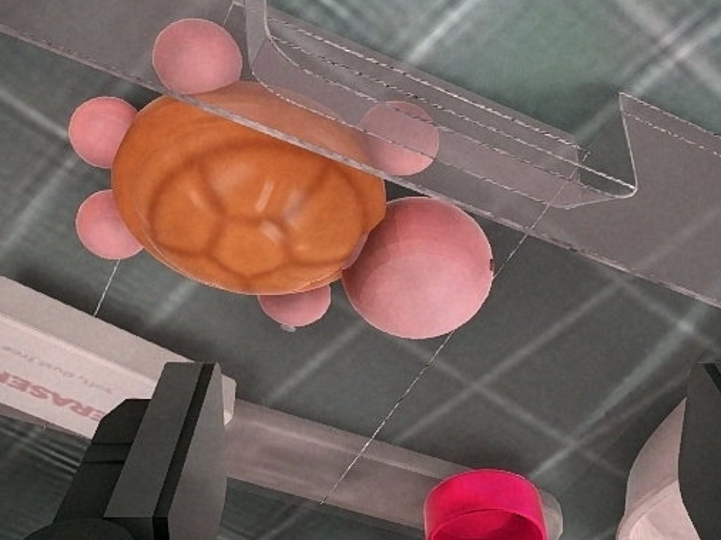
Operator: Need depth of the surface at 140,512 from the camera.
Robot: ~109 mm
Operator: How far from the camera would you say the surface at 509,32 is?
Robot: ~202 mm
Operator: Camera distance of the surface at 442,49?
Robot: ~205 mm
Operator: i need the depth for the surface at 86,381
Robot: ~234 mm
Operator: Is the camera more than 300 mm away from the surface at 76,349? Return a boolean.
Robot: false
